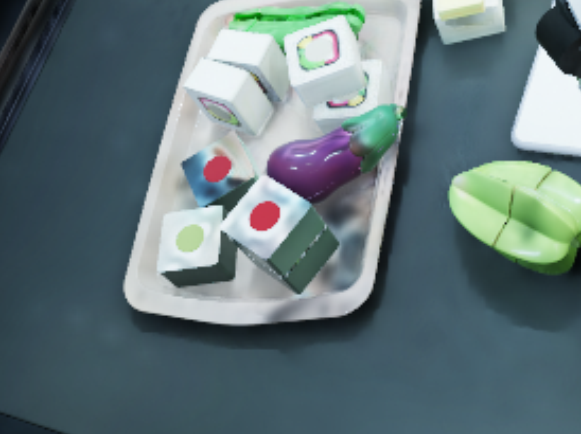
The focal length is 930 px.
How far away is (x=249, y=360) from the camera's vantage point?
490mm

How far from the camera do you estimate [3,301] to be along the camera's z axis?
0.576 meters

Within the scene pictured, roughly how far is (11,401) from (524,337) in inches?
11.48

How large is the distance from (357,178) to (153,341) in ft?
0.474

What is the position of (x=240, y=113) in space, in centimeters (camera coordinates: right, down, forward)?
(-2.8, -5.9, 53.9)

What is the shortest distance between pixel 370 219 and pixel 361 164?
30 mm

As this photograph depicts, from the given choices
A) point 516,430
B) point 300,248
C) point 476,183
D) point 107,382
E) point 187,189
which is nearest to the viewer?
point 516,430

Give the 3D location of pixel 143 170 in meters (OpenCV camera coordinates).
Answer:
(-0.090, -0.028, 0.584)

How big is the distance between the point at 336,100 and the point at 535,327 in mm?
171

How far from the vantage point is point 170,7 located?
645mm

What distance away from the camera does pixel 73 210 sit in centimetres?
59.0

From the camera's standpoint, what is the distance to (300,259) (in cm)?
47.9

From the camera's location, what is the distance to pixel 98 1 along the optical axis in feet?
2.219

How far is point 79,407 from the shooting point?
20.35 inches

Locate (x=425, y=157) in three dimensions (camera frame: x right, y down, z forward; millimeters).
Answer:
(74, -33, 509)

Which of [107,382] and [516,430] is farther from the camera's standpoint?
[107,382]

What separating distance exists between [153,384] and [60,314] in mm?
84

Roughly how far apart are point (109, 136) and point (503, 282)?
11.08 inches

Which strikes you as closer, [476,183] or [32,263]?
[476,183]

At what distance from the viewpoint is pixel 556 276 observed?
44.6cm

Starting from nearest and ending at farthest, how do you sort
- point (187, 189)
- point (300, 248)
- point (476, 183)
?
point (476, 183) < point (300, 248) < point (187, 189)

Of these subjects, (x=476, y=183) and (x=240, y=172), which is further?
(x=240, y=172)

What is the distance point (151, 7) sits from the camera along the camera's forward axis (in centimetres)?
65.2
